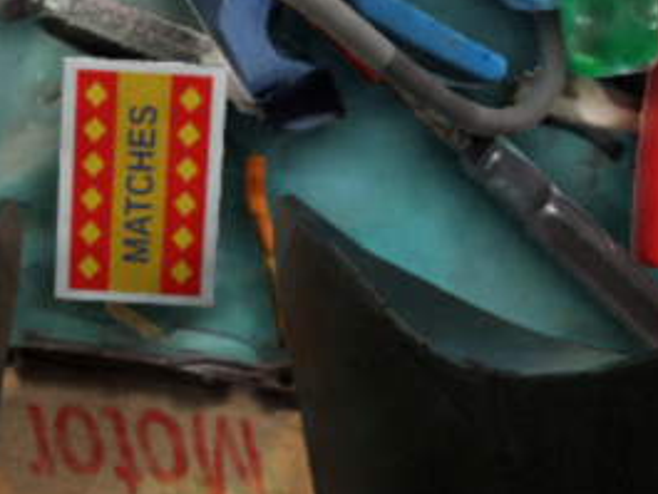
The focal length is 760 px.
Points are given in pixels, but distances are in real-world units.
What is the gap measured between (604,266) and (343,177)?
0.056 metres

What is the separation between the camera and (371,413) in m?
0.098

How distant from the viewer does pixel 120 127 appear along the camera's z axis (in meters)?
0.145

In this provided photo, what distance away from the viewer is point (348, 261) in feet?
0.355

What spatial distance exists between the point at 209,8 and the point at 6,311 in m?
0.073

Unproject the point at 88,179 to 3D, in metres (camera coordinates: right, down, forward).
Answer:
(-0.048, -0.013, 0.146)

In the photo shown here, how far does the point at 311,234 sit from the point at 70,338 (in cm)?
7.4

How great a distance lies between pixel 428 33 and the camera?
16.1 cm

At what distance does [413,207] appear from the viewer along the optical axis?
0.582ft

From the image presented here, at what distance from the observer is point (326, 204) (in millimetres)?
173

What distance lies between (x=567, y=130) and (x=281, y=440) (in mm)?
95

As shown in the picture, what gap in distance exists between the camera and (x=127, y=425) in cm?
17.3

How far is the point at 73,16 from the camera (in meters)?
0.153

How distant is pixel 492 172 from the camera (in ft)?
0.555

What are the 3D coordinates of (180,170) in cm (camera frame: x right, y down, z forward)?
(-3.0, -1.5, 14.9)

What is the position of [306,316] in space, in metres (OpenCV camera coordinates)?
(-0.004, 0.011, 0.128)
